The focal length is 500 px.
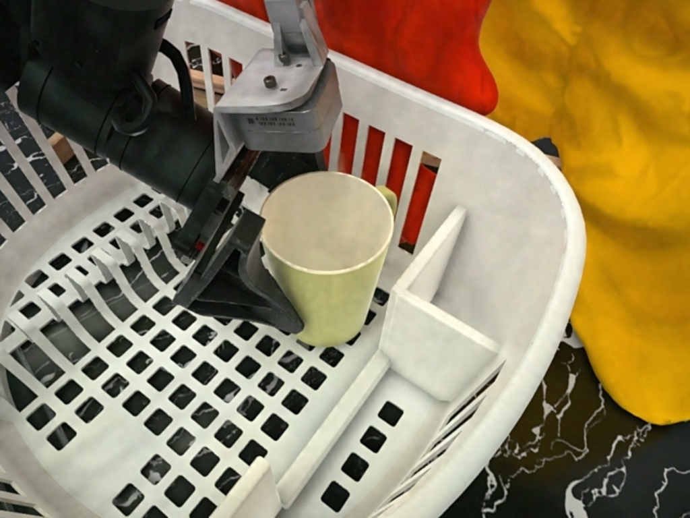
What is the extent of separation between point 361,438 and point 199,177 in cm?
20.8

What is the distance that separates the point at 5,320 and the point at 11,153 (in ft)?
0.417

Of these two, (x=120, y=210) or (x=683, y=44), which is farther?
(x=120, y=210)

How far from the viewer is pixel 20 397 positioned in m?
0.367

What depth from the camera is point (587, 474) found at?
34.1cm

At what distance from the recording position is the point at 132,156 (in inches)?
10.75

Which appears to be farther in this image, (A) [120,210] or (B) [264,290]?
(A) [120,210]

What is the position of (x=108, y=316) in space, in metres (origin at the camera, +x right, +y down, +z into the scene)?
(-0.181, 0.044, 0.380)

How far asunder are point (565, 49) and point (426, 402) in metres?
0.293

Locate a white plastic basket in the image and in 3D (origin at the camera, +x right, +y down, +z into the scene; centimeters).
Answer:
[465,287], at (9.1, 2.2, 37.6)

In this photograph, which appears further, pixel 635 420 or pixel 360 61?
pixel 635 420

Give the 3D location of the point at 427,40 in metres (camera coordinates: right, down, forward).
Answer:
(0.046, -0.121, 0.276)

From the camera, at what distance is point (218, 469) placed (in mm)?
323

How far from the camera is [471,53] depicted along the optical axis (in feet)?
0.931

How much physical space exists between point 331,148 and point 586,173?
206 millimetres

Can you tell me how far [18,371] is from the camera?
33.6 centimetres

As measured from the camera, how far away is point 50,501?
303 mm

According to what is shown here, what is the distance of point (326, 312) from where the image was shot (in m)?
0.326

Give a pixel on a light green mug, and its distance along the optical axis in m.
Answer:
[310,251], 0.387 m
